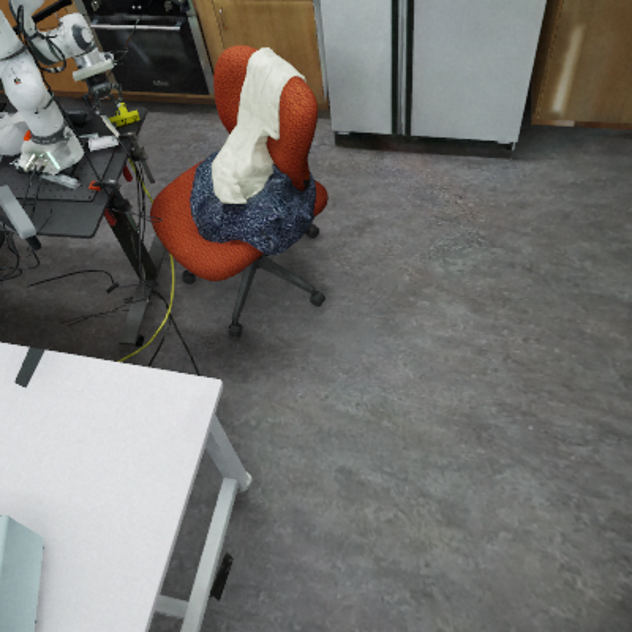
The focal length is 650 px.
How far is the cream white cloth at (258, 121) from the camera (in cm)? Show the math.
Physical size ≈ 50.1 cm
Edge pixels: (229, 203), (281, 58)
Apparent size = √((281 - 229)² + (203 - 58)²) = 154 px
Depth = focal length × physical size / apparent size = 650 × 50.1 / 154 = 211.5 cm
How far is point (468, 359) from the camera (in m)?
2.417
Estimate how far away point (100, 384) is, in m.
1.670
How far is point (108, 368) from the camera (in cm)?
169.6
